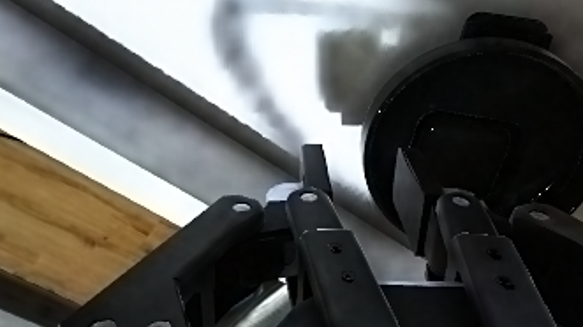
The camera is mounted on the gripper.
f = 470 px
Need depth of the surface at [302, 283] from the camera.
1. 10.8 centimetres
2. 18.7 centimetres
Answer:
1
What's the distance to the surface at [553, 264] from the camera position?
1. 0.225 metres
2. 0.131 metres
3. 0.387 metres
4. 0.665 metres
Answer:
2
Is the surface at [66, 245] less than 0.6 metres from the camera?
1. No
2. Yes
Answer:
1
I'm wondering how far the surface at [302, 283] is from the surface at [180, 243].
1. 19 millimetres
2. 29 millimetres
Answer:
2
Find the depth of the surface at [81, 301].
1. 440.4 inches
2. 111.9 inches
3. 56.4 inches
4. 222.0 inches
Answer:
3
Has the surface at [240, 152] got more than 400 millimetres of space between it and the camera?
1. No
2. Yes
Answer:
1
